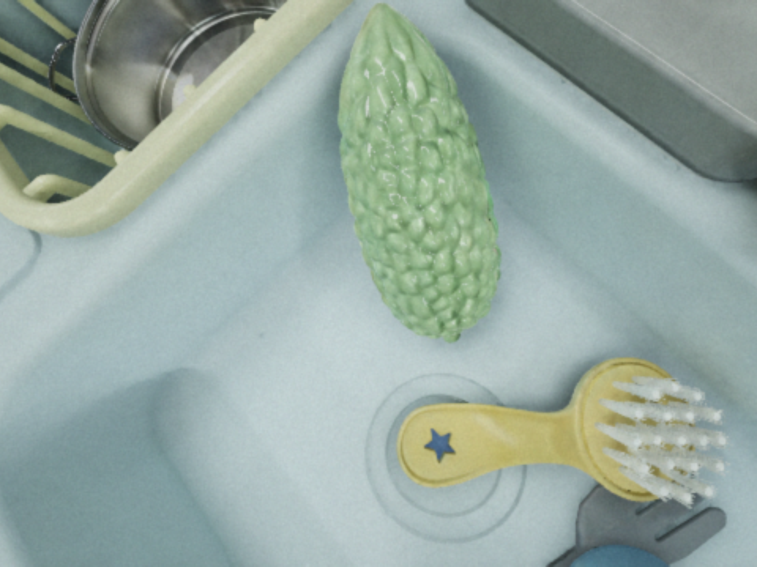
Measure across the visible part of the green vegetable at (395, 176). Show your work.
Real span: about 3.8 cm
Edge pixels: (347, 188), (482, 157)
Span in pixels = sqrt((482 - 347)^2 + (188 - 157)^2) = 139 px
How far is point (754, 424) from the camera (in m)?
0.105
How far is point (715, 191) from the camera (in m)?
0.071
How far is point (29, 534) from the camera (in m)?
0.088
